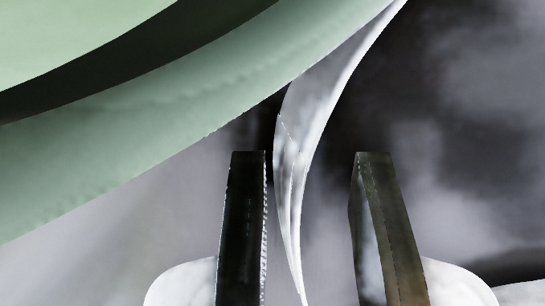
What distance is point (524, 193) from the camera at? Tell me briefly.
Close to 4.0in.
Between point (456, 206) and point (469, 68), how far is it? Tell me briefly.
About 1.3in.
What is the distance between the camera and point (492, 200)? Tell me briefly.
Point (492, 200) sits about 4.1in away.
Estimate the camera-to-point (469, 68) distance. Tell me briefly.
3.7in, roughly.
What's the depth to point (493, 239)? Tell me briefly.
About 4.3in.
